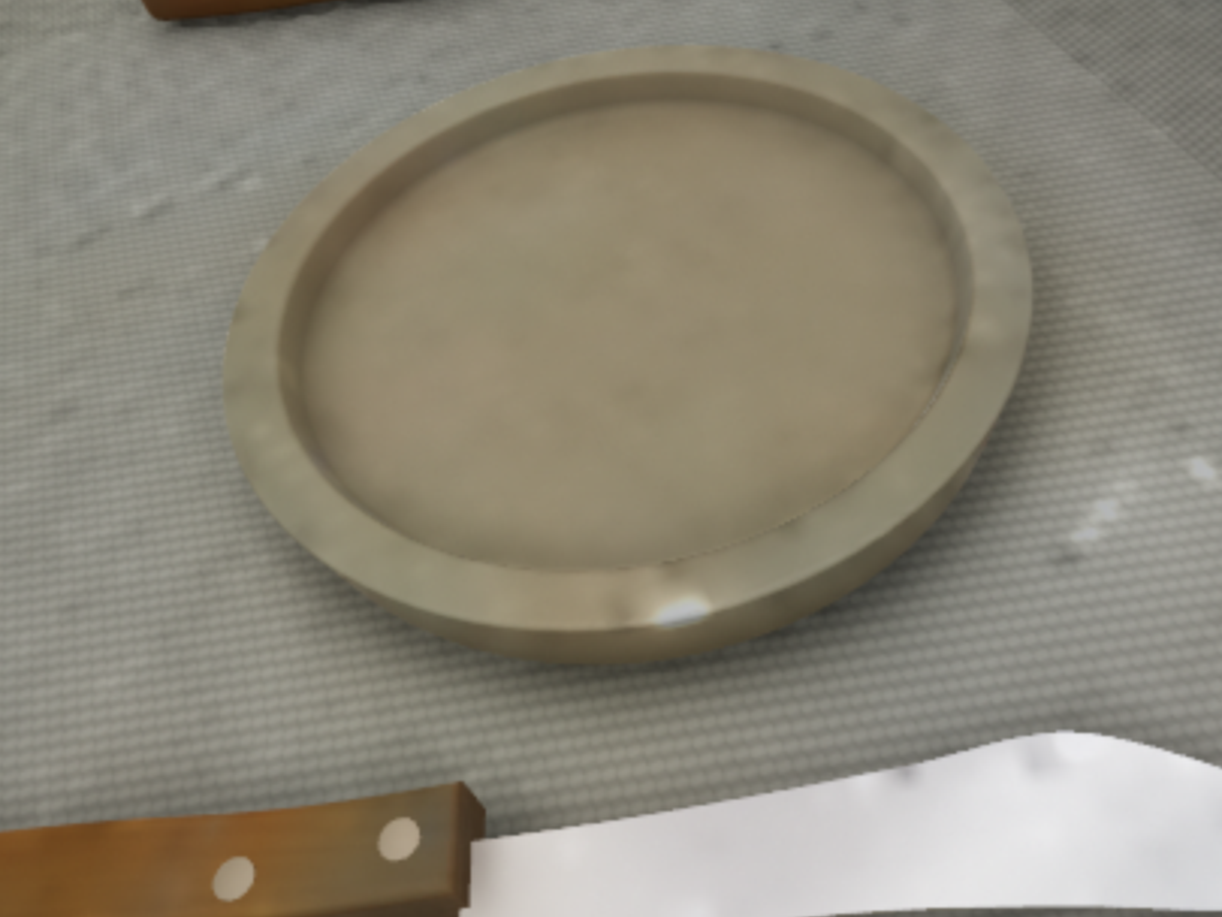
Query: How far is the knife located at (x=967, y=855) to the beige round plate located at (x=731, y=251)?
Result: Somewhere around 0.103 m.
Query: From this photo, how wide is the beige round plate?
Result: Just about 0.123 m.
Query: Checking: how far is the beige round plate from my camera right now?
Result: Maybe 0.175 m.
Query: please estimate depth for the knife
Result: Somewhere near 0.117 m.
